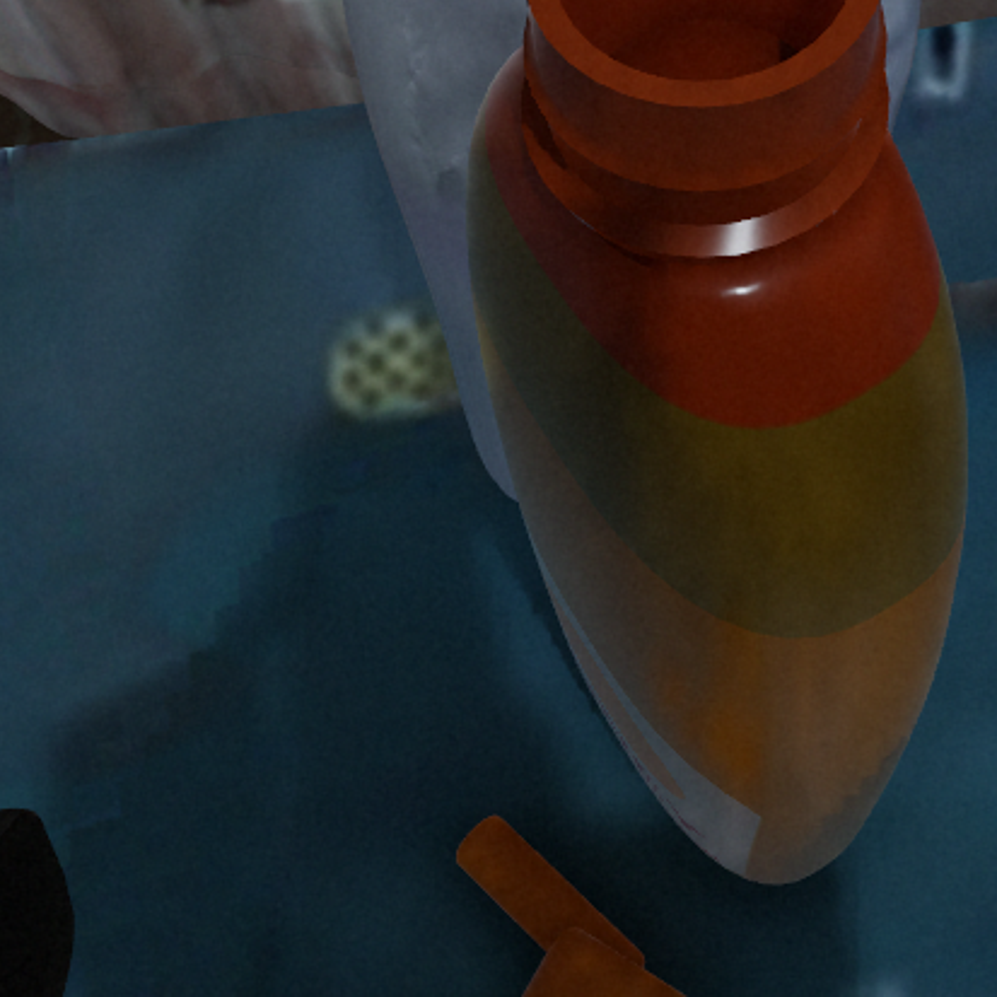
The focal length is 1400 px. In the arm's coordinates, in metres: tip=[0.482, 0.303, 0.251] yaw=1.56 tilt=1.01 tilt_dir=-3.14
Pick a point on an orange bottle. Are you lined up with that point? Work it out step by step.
Orange bottle: pixel (761, 500)
Spot straight below the gripper: (697, 971)
Gap right in the picture ≈ 0.007 m
Gap up in the picture ≈ 0.027 m
Picture right, in the arm's axes = (cos(yaw), sin(yaw)) = (cos(1.56), sin(1.56)) = (0.011, 1.000)
Picture up, in the arm's axes = (-sin(yaw), cos(yaw)) = (-1.000, 0.011)
Move = gap right · picture right + gap up · picture up = 0.007 · (0.011, 1.000) + 0.027 · (-1.000, 0.011) = (-0.027, 0.007) m
Goal = tip + move = (0.482, 0.303) + (-0.027, 0.007) = (0.455, 0.310) m
Distance to move = √((-0.027)² + 0.007²) = 0.028 m
Lined up (within 0.02 m)? 0.028 ≥ 0.02, so no
